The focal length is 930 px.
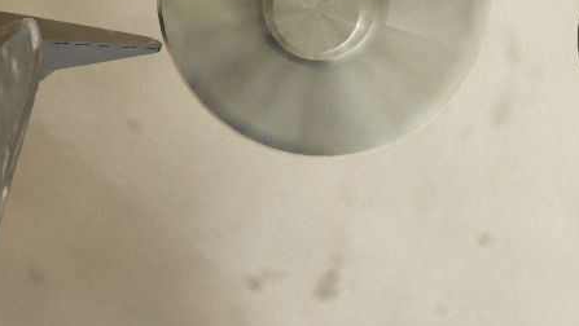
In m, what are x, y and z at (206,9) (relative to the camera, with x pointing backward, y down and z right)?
(-0.159, -0.026, -0.014)

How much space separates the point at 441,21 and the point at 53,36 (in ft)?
0.321

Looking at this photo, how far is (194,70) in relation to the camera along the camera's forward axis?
16.3cm

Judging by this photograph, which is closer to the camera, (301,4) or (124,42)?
(301,4)

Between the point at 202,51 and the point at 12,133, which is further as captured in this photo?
the point at 202,51

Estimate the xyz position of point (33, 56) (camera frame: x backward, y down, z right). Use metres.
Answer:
(-0.127, -0.015, -0.035)

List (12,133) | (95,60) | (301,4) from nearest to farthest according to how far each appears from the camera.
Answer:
1. (12,133)
2. (301,4)
3. (95,60)

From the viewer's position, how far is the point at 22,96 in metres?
0.121

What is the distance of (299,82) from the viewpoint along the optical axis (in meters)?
0.161

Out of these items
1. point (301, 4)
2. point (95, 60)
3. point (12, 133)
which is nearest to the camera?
point (12, 133)

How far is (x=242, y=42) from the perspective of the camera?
160mm

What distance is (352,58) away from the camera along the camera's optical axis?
15.8 centimetres

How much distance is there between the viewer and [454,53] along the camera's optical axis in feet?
0.516

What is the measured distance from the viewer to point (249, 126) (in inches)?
6.50

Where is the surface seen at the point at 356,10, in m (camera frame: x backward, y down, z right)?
(-0.149, -0.024, 0.011)

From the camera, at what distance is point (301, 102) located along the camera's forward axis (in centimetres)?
16.2

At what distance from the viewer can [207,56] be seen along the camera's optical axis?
16.2 cm

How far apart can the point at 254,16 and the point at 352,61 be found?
0.061 feet

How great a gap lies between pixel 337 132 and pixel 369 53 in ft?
0.050
